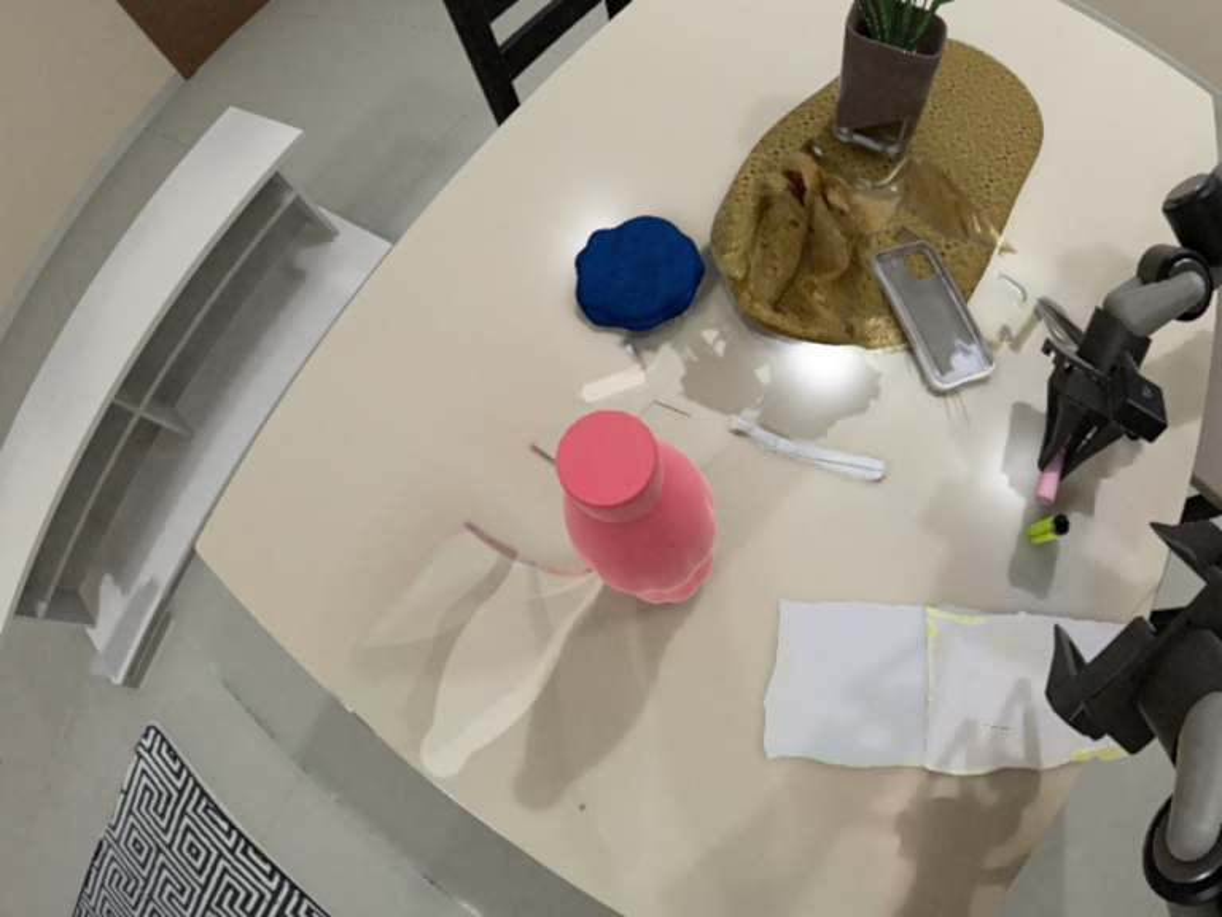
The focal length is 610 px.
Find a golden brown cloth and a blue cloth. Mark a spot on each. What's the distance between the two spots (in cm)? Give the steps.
Golden brown cloth: at (785, 220), depth ≈ 53.4 cm
Blue cloth: at (629, 292), depth ≈ 52.9 cm
Difference in the image plane ≈ 16.7 cm
Depth difference = 53.4 - 52.9 = 0.5 cm
Straight-line distance = √(difference in the image plane² + depth difference²) = √(16.7² + 0.5²) = 16.7 cm
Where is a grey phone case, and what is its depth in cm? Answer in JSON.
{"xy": [918, 316], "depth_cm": 50.8}
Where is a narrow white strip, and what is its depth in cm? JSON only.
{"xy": [864, 464], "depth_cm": 48.2}
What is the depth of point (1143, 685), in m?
0.21
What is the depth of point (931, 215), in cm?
53.6
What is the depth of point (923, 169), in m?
0.55
